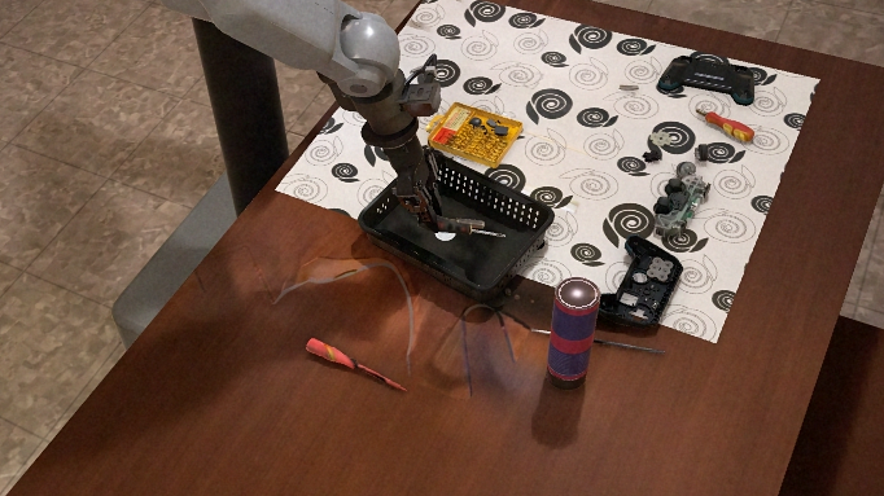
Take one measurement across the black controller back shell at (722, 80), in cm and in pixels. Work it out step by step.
Actual size ≈ 14.4 cm
Opposite edges: (665, 70), (754, 87)
Size in pixels = sqrt((754 - 665)^2 + (87 - 70)^2) = 91 px
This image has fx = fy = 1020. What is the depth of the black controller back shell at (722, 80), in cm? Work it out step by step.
Distance = focal length * actual size / size in pixels = 1020 * 14.4 / 91 = 161.4 cm
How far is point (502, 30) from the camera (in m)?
1.91
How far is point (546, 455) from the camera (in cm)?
131.2
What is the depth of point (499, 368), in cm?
140.8
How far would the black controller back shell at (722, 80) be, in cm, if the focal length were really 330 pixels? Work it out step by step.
Distance = focal length * actual size / size in pixels = 330 * 14.4 / 91 = 52.2 cm
